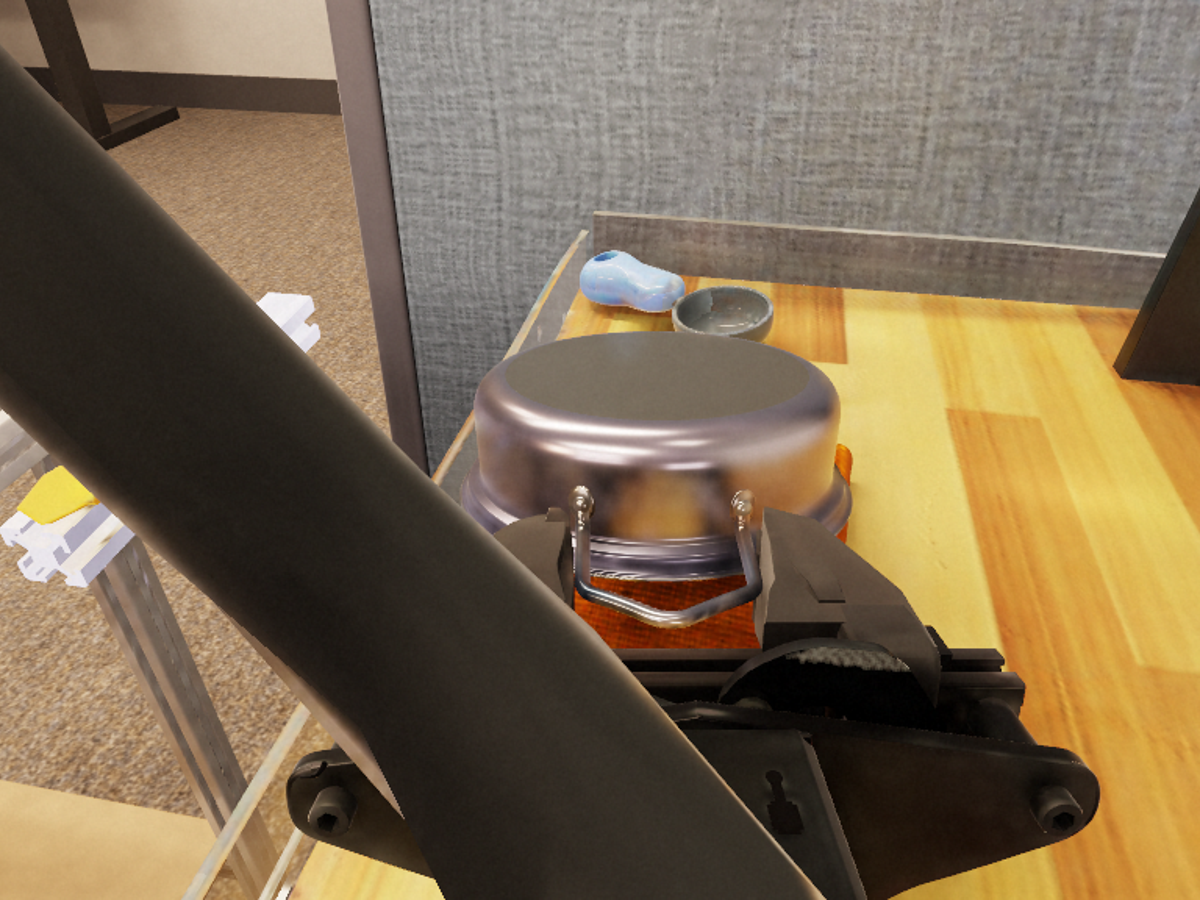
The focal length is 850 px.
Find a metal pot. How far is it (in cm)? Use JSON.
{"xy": [578, 430], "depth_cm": 17.2}
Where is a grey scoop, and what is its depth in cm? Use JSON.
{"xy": [605, 285], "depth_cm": 32.9}
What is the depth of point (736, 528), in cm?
17.4
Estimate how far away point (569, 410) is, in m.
0.179
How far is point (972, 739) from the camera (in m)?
0.106
